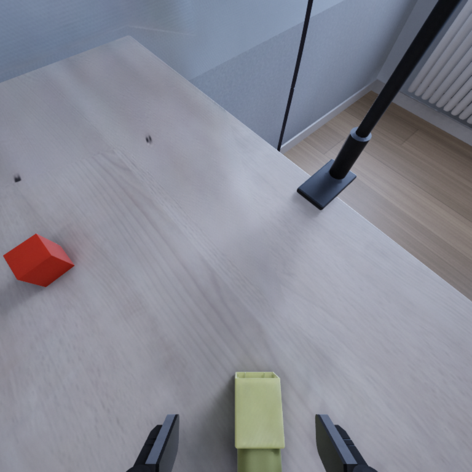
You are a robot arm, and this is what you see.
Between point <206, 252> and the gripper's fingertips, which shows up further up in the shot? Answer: point <206, 252>
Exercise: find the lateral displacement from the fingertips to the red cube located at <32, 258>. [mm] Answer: left: 180 mm
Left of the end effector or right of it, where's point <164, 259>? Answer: left
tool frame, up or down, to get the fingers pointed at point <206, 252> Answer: up
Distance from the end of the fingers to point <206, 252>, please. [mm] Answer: 135 mm
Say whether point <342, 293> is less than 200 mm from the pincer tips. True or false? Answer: true
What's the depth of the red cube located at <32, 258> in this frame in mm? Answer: 190 mm
